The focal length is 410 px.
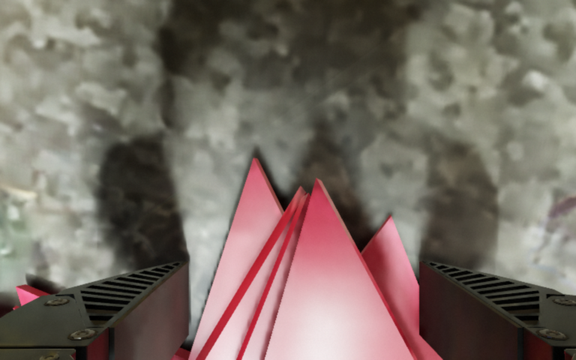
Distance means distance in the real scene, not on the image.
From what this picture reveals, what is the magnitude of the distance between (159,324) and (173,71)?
0.274 ft

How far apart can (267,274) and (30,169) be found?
0.09 meters

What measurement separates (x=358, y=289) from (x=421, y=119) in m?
0.07

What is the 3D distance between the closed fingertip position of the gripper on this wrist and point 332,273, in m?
0.05

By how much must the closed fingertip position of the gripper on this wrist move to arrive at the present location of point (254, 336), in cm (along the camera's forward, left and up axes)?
(-3.5, 1.6, -0.6)

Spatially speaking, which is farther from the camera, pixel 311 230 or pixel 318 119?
pixel 318 119

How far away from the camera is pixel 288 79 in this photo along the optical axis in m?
0.14

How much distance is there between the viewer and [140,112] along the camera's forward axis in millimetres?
146

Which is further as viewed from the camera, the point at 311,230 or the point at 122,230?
the point at 122,230

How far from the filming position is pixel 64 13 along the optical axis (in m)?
0.14

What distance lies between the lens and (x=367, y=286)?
122 millimetres

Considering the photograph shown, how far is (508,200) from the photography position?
5.96 inches

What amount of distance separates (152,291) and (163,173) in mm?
49

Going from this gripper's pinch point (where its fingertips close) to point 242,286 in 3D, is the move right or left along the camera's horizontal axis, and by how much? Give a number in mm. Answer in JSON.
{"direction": "left", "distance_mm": 22}

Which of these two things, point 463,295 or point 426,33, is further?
point 426,33

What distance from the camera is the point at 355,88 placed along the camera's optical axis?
0.478 feet

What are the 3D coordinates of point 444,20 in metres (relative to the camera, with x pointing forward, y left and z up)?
(0.143, -0.054, 0.055)

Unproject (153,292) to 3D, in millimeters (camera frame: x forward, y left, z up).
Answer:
(113, 37, -31)

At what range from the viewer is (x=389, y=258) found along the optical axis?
0.15m

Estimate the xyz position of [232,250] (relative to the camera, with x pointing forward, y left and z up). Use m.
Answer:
(0.144, 0.019, -0.025)

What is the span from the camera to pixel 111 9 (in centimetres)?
14.1

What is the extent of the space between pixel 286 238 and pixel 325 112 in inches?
1.85

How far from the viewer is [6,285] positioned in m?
0.15

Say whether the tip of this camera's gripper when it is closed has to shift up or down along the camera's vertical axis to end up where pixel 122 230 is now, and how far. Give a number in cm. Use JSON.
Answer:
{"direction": "up", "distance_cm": 2.5}
